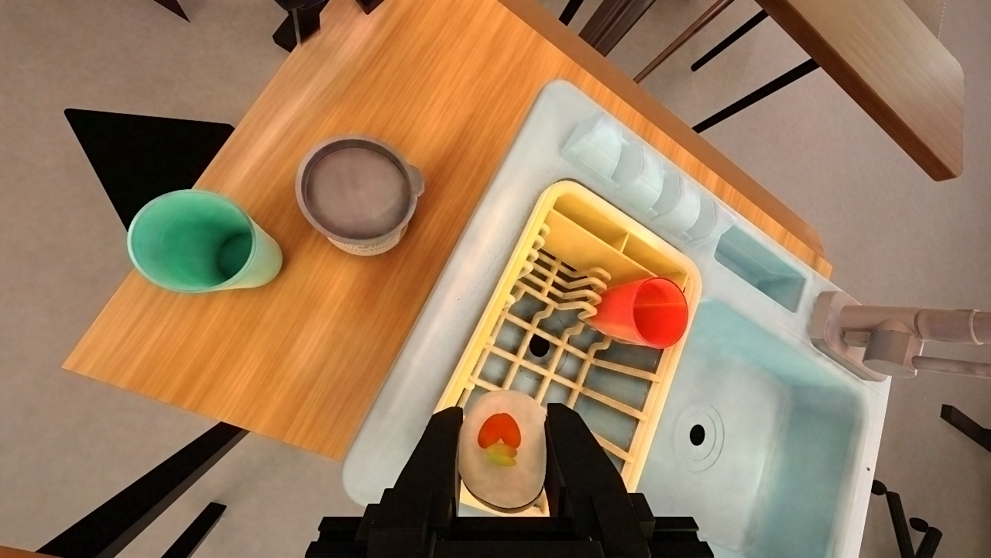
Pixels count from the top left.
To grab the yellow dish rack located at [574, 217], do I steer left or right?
right
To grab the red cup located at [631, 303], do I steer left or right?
right
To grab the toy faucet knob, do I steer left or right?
right
